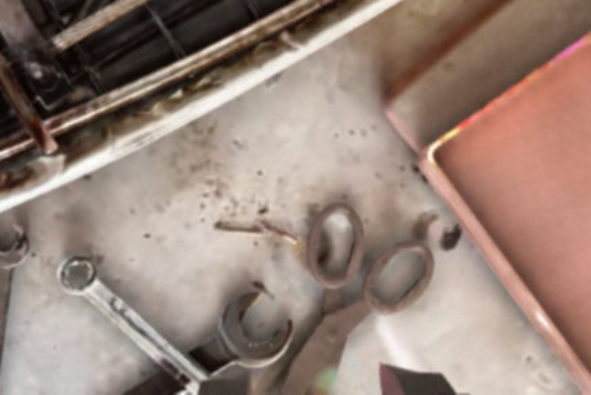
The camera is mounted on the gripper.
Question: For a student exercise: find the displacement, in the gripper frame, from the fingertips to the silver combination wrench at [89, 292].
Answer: Left by 97 mm; up by 1 mm; forward by 114 mm.

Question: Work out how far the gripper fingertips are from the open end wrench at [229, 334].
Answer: Roughly 122 mm.

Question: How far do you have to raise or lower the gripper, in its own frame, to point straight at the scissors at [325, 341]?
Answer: Down by 23 mm.

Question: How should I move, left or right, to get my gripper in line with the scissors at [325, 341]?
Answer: Right.

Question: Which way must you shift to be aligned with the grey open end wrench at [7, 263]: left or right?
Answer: Left.

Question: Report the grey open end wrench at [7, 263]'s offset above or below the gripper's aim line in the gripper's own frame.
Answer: Up by 14 mm.

